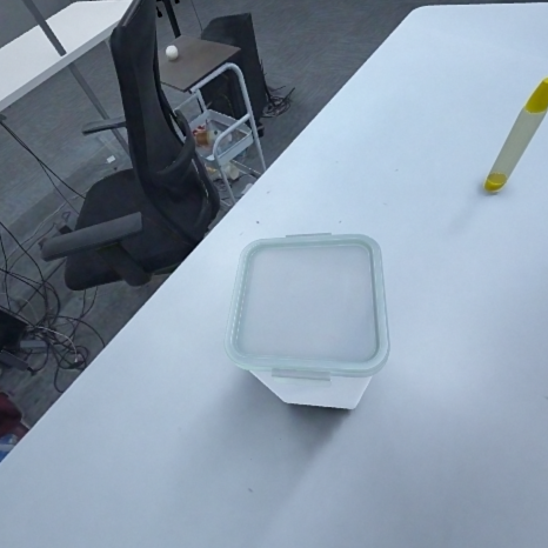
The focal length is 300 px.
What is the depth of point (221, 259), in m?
0.466
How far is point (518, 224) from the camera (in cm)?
37.8
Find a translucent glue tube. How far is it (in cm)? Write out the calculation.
Position in the image: (519, 141)
Edge pixels: (488, 191), (533, 113)
Size in pixels = √((533 − 488)² + (191 − 113)²) = 90 px
Physical size ≈ 10.4 cm
Distance = focal length × physical size ÷ size in pixels = 300 × 10.4 ÷ 90 = 34.7 cm
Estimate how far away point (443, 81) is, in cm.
55.5
